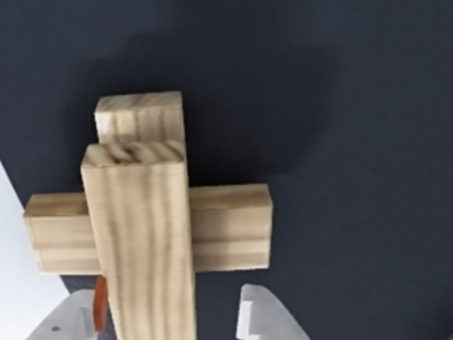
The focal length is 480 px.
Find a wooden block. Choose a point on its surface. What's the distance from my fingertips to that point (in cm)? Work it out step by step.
Where the fingertips would meet: pixel (172, 294), depth ≈ 10.2 cm
Wooden block: pixel (159, 271), depth ≈ 11.4 cm
Forward = object depth - fingertip depth = 11.4 - 10.2 = 1.2 cm
Right of the fingertips ≈ -0.3 cm
Down from the fingertips ≈ -0.2 cm
Distance = √(forward² + right² + down²) = √(1.2² + (-0.3)² + (-0.2)²) = 1.3 cm
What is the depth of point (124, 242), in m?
0.110
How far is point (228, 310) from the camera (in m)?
0.165
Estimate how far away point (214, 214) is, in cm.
11.8
